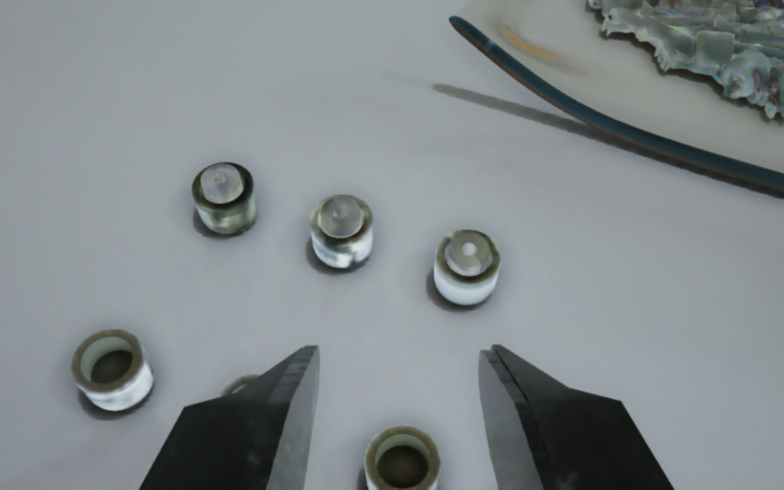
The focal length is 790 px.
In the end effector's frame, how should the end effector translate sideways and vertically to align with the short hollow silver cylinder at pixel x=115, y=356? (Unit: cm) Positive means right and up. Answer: -6.1, -1.6
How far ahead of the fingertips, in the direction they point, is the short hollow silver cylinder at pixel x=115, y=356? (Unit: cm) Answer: 4.1
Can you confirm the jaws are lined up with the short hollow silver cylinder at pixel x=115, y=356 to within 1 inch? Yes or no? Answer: no
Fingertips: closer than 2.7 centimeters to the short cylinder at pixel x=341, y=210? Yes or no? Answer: no
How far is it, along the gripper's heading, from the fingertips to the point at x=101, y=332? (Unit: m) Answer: 0.039
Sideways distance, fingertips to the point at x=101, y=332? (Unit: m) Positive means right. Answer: -0.063
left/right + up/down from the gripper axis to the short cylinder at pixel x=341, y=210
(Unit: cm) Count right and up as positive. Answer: -1.3, 1.2
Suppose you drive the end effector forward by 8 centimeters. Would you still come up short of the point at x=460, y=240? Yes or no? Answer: no
